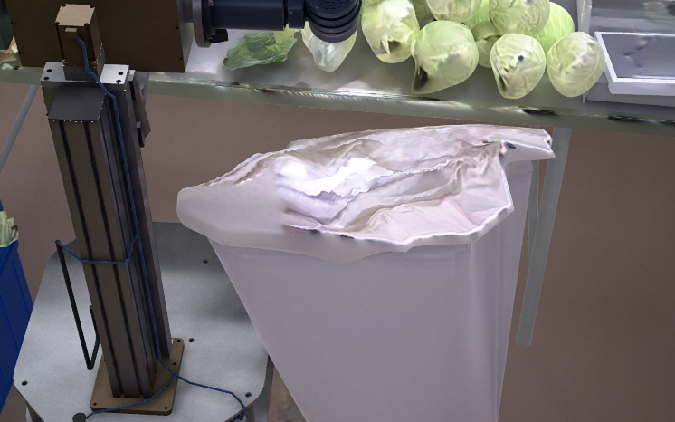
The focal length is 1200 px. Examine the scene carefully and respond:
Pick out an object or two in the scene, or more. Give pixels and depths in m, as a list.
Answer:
- cabbage (389, 40): 2.439 m
- green leaf (264, 42): 2.562 m
- tall pale container (404, 331): 2.340 m

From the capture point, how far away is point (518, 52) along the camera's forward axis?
7.809 ft

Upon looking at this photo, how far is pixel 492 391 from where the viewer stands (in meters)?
2.725

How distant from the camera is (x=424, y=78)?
2442 millimetres

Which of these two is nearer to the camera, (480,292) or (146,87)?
(146,87)

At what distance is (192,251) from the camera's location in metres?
2.777

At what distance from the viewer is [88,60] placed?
1.933 metres

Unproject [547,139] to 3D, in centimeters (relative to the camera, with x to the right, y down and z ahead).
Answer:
(42.2, -14.2, 239.8)

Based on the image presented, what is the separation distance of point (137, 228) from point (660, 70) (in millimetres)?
1090

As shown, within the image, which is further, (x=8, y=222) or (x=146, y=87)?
(x=8, y=222)

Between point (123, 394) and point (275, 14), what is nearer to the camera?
point (275, 14)

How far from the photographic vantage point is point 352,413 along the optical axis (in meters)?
2.522

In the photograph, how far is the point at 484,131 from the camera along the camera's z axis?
7.812ft

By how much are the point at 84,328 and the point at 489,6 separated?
1.111 metres

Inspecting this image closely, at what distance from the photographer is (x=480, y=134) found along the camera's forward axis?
93.37 inches

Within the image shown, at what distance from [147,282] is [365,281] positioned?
1.384 feet

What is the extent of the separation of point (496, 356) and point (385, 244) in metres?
0.616

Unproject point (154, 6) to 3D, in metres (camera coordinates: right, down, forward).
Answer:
(-0.306, -0.341, 1.997)
